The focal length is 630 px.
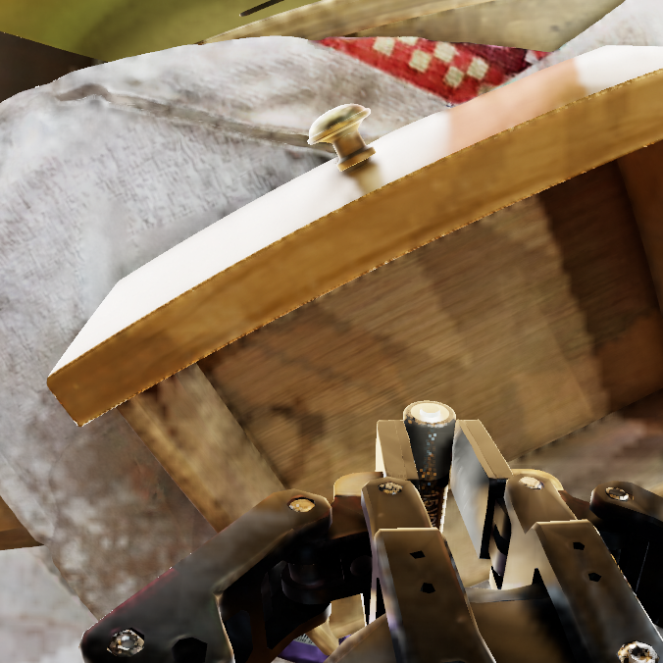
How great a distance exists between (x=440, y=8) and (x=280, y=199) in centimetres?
9.6

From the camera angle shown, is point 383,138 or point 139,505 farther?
point 139,505

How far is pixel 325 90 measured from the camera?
0.211 metres

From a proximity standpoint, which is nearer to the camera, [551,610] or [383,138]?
[551,610]

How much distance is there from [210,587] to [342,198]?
0.103 m

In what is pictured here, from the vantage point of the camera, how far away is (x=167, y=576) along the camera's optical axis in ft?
0.311

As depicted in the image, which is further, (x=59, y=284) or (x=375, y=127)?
(x=59, y=284)

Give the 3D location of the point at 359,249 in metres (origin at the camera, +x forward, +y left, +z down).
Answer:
(0.156, -0.007, -0.021)

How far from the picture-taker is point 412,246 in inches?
6.17

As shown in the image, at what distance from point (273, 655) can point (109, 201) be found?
180mm

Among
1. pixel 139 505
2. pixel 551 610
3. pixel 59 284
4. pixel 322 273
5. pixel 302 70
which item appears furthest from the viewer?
pixel 139 505

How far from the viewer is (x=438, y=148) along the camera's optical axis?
160mm

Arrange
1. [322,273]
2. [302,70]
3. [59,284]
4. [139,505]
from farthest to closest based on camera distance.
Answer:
[139,505]
[59,284]
[302,70]
[322,273]

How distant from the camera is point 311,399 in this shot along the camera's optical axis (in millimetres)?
245

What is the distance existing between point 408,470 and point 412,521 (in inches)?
1.05

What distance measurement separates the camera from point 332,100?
21.4 centimetres

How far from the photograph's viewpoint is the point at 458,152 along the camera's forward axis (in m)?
0.148

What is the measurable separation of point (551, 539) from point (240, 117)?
0.174 meters

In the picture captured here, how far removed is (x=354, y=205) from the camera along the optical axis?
5.98 inches

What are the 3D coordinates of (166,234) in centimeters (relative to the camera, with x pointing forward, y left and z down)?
(23.5, 6.3, -3.8)

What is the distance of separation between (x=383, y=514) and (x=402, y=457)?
3.2 cm

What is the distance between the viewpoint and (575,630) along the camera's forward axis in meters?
0.077

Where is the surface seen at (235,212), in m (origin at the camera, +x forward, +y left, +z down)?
(0.227, 0.035, -0.044)
